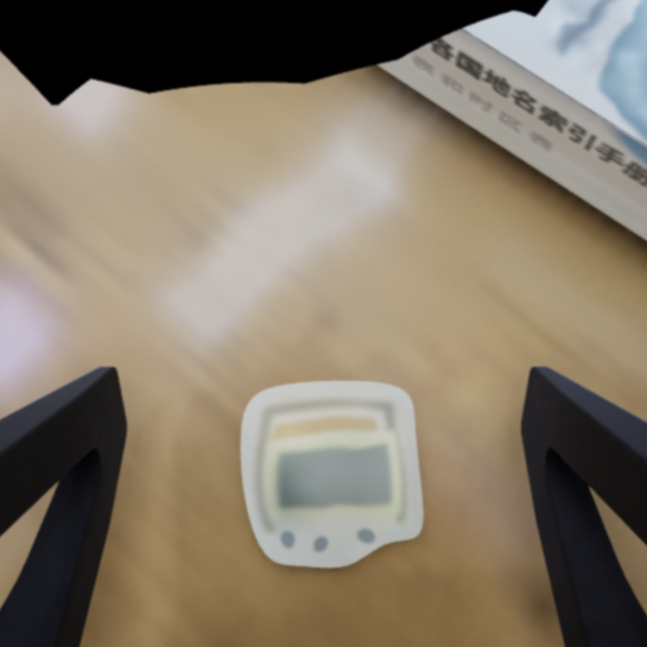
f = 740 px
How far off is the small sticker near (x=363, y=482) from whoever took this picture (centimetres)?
14.6
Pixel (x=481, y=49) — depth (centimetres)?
12.8
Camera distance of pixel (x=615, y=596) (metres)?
0.106
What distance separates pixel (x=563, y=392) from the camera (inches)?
4.3
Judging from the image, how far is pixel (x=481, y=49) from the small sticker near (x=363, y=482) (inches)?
3.3
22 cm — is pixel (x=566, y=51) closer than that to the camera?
yes
